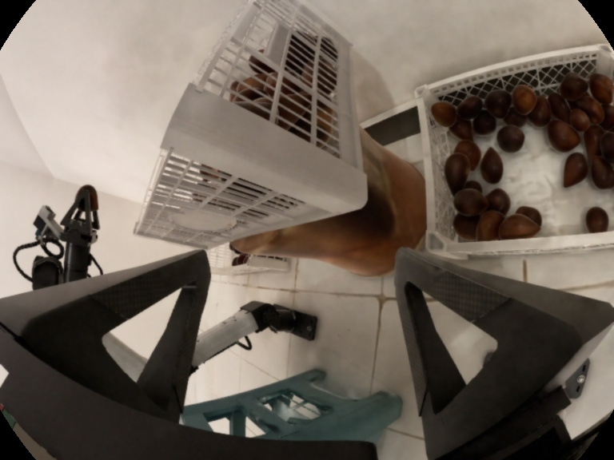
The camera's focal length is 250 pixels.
Closer to the jaws, the point at (349, 172) or is it the white crate seen at (218, 122)?
A) the point at (349, 172)
B) the white crate seen at (218, 122)
Answer:
B
In the tool frame, what is the left/right and up/down move toward the point at (197, 124)?
A) 52 mm to the right, 53 mm down
B) 52 mm to the left, 53 mm up
C) 52 mm to the left, 53 mm down
D) 52 mm to the right, 53 mm up
Answer:
B
Is the point at (433, 249) to the gripper's left or to its right?
A) left
B) right
Answer:
B
